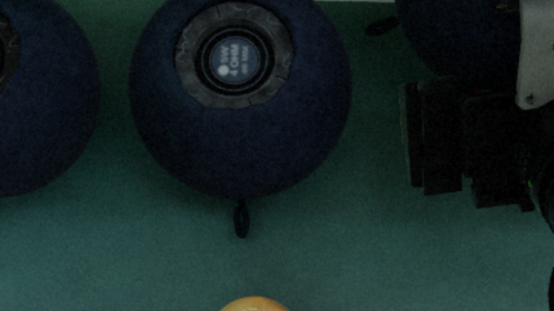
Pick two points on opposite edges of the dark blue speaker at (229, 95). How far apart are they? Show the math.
True size ≈ 12.5 cm
Opposite edges: (160, 165), (320, 5)
Size in pixels = √((320 − 160)² + (165 − 5)²) = 226 px
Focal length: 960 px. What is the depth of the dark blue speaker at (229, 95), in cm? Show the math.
Distance = focal length × true size ÷ size in pixels = 960 × 12.5 ÷ 226 = 53.1 cm
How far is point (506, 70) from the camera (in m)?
0.496
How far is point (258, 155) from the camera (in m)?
0.517
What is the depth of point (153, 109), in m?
0.524
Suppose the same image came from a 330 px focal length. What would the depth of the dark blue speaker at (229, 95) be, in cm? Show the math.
Distance = focal length × true size ÷ size in pixels = 330 × 12.5 ÷ 226 = 18.3 cm
